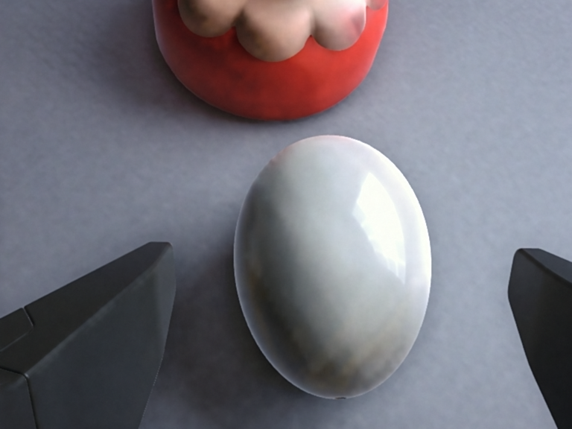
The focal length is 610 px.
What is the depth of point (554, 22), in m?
0.197
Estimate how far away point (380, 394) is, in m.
0.136
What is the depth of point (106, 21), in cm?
17.6
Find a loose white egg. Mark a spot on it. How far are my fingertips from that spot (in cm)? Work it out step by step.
Where the fingertips would meet: pixel (341, 272), depth ≈ 11.3 cm
Loose white egg: pixel (330, 302), depth ≈ 10.6 cm
Ahead = object depth − fingertip depth = 10.6 − 11.3 = -0.7 cm
Right of the fingertips ≈ -0.3 cm
Down from the fingertips ≈ 0.5 cm
Distance = √(ahead² + right² + down²) = √((-0.7)² + (-0.3)² + 0.5²) = 0.9 cm
